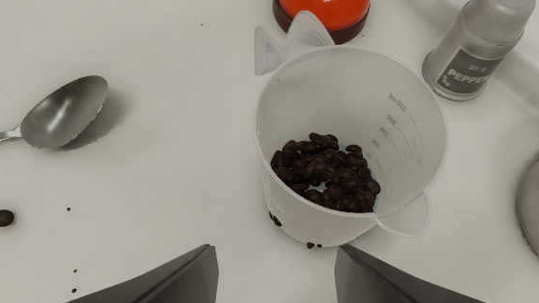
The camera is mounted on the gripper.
**Question:** how far are the fingertips from the spoon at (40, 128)? Reply in plain English.
**Answer:** The gap between the jaw tips and the spoon is about 0.215 meters.

**Question:** lateral offset of the clear jug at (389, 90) from the end effector's fingertips. Reply in plain English.
**Answer:** The left-right offset of the clear jug with respect to the end effector is 0.055 meters to the right.

**Question:** Must the jaws be moved left so they line up with the grey shaker at (469, 62)? Answer yes or no.
**Answer:** No

**Question:** my fingertips and the spot at (144, 112): how far apart? Reply in plain English.
**Answer:** Distance from the claw tips to the spot at (144, 112) is estimated at 0.193 meters.

